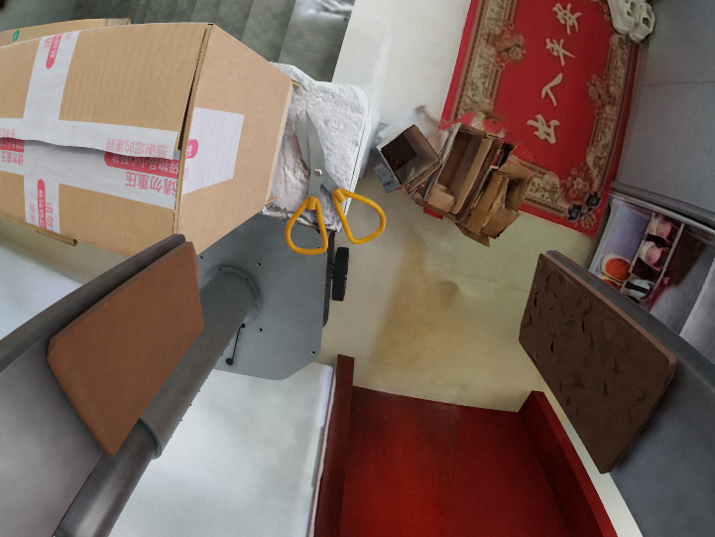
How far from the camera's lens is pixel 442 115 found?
1120 millimetres

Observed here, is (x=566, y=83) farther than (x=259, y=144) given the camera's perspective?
Yes

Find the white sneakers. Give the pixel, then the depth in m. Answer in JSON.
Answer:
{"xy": [632, 22], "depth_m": 0.816}

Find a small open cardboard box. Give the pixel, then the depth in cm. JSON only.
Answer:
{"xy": [410, 149], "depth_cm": 117.2}

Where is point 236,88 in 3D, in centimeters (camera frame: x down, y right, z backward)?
(-11.6, -7.8, -19.1)

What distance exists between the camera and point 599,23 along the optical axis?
0.909 m

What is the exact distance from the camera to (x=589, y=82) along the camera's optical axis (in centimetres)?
101.7

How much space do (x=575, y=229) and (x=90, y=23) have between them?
161.5 cm

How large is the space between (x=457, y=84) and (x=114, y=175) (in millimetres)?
1206

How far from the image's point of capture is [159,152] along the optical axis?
151 mm

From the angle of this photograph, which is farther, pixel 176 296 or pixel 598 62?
pixel 598 62

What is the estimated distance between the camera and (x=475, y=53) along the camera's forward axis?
1.024 metres

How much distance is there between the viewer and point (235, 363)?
1.087 m

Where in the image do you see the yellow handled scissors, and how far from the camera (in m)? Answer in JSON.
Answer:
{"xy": [309, 143], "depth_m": 0.381}

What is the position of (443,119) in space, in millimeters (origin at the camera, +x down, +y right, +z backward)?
(-535, 311, -1125)

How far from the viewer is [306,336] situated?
1.032m

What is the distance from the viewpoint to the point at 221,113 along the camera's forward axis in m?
0.184

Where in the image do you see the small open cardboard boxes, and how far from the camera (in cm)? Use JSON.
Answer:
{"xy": [502, 182], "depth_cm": 83.6}

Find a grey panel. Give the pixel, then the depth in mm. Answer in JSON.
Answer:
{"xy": [660, 204], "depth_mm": 834}

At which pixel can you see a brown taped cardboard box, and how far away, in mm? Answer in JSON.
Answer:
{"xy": [54, 126], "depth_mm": 144}

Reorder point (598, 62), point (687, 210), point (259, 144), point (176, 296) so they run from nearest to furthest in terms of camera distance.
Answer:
point (176, 296)
point (259, 144)
point (687, 210)
point (598, 62)

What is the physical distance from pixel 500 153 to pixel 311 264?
812 millimetres

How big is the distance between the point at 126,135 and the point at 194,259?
130 millimetres
